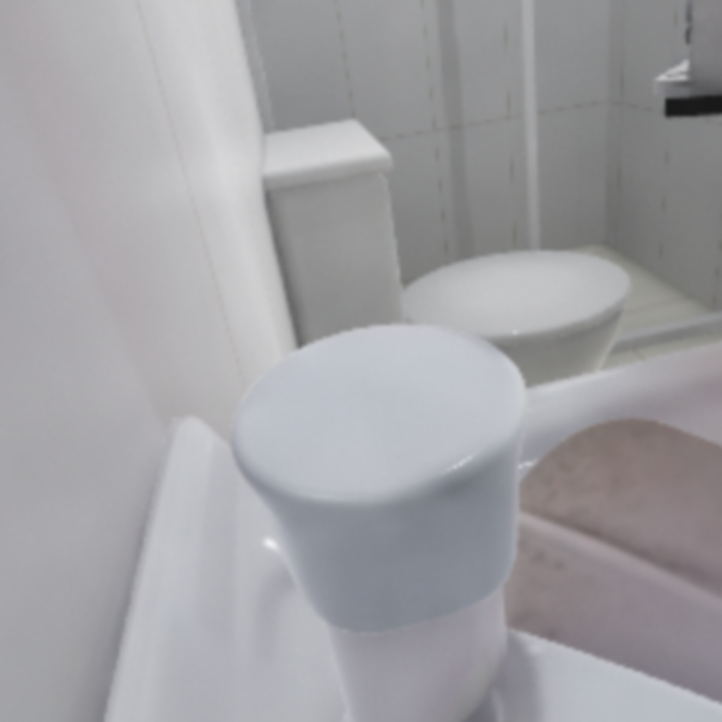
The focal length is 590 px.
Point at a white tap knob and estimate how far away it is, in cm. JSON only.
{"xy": [437, 463], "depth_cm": 6.5}
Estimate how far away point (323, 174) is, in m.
0.84
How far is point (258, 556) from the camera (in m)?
0.16
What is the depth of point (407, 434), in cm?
7.0
